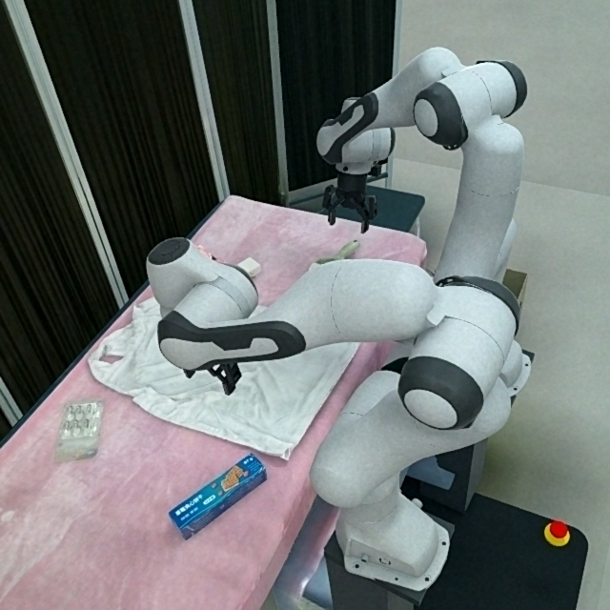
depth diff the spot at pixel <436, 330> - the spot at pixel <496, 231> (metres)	-0.47
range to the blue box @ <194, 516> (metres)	1.40
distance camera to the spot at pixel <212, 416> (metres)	1.63
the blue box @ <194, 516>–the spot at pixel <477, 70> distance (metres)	1.01
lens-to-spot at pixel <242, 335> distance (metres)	0.93
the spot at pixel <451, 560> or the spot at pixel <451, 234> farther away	spot at pixel <451, 560>
